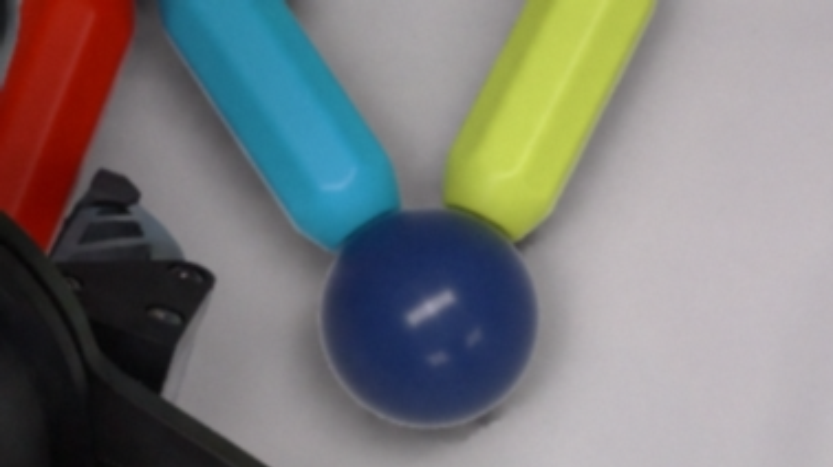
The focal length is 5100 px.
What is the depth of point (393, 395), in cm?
79.1
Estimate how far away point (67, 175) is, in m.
0.80
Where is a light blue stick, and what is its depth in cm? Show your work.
Pixel: (274, 73)
Edges: (233, 136), (330, 71)
Size in pixels = √((330 - 233)² + (136 - 71)²) = 117 px
Physical size ≈ 1.8 cm
Distance = focal length · physical size / size in pixels = 5100 · 1.8 / 117 = 78.5 cm
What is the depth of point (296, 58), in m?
0.80
